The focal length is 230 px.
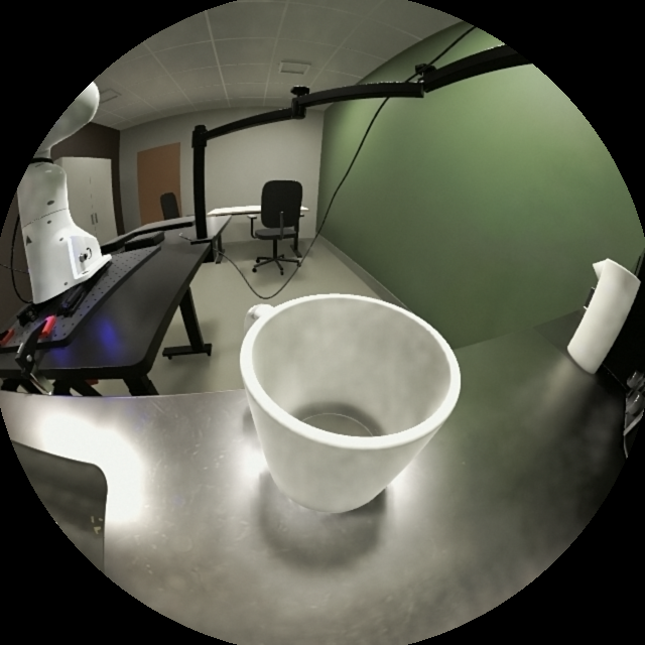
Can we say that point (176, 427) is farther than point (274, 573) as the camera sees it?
Yes

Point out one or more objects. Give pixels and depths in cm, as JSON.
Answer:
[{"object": "paper towel roll", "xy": [581, 346], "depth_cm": 21.7}, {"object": "white mug", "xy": [315, 395], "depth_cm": 15.6}]

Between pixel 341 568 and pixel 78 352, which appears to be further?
pixel 78 352

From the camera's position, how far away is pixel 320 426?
0.493ft

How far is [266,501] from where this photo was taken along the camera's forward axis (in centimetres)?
10.8

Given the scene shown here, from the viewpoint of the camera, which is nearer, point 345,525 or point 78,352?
point 345,525

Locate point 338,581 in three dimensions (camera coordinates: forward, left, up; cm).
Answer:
(6.7, -0.8, -14.1)

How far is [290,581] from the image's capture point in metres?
0.066

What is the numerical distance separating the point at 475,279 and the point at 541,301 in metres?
0.470

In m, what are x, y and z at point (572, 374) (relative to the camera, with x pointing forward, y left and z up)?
(0.204, -0.404, -0.084)

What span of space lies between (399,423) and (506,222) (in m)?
1.346

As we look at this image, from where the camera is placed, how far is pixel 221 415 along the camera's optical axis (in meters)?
0.159

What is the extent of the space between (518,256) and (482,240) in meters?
0.269

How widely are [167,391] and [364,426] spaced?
1.405 meters

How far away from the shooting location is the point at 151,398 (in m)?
0.158

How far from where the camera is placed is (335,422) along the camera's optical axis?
0.154 metres

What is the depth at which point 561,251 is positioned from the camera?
0.597 m

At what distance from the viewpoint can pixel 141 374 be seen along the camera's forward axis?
0.184m
